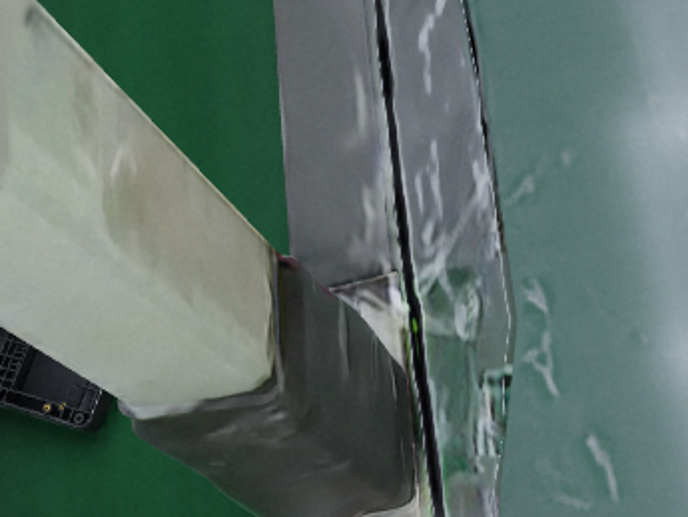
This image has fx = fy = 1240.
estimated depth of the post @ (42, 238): 22.3 cm
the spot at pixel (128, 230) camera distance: 24.3 cm
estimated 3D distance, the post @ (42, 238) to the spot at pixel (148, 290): 3.2 cm
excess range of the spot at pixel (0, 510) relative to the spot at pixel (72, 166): 22.9 cm
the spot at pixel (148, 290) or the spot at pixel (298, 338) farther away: The spot at pixel (298, 338)
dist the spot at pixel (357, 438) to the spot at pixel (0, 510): 17.7 cm
